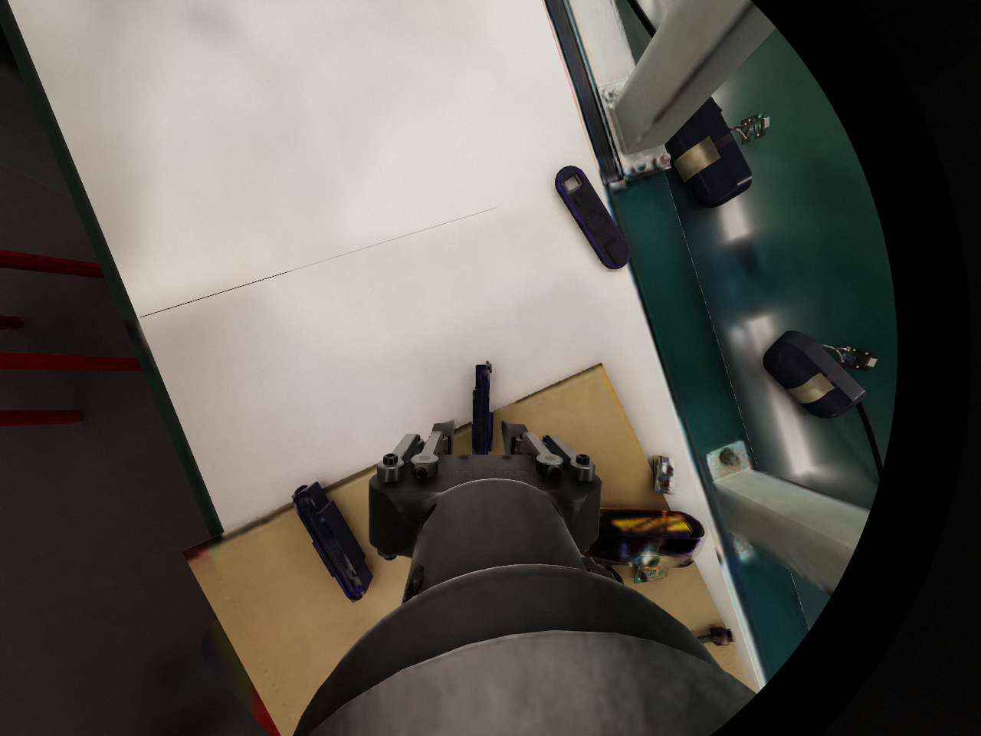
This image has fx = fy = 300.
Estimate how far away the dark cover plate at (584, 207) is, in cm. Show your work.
Actual size ≈ 9.6 cm
Edges: (561, 167), (623, 266)
Size in the image = √((623 - 561)² + (266 - 167)²) = 117 px
Distance = focal length × actual size / size in the image = 300 × 9.6 / 117 = 24.6 cm
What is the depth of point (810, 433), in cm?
31.2
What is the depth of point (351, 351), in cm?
24.4
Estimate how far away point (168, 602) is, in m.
0.95
